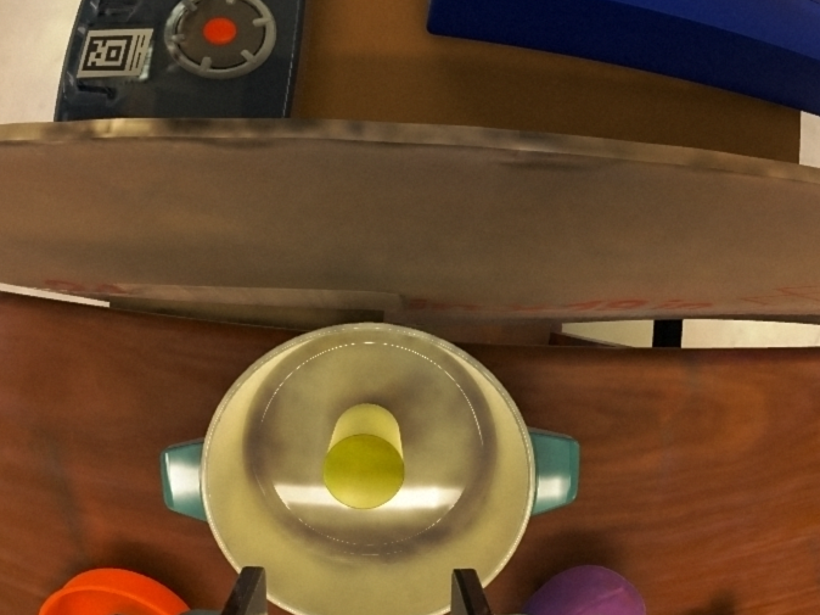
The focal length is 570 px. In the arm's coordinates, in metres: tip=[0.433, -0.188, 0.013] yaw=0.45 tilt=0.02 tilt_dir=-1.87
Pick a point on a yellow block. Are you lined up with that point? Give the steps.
Yellow block: pixel (363, 468)
Going straight down, the gripper lands at: (365, 492)
Error right in the image ≈ 0.000 m
Error up in the image ≈ 0.031 m
Image right, in the arm's axes = (cos(yaw), sin(yaw)) = (cos(0.45), sin(0.45)) = (0.900, 0.435)
Image up, in the arm's axes = (-sin(yaw), cos(yaw)) = (-0.435, 0.900)
Move = error right × image right + error up × image up = 0.000 × (0.900, 0.435) + 0.031 × (-0.435, 0.900) = (-0.013, 0.028) m
Target = tip + move = (0.433, -0.188) + (-0.013, 0.028) = (0.420, -0.160) m
Distance to move = √((-0.013)² + 0.028²) = 0.031 m
Lined up (within 0.02 m)? 0.031 ≥ 0.02, so no
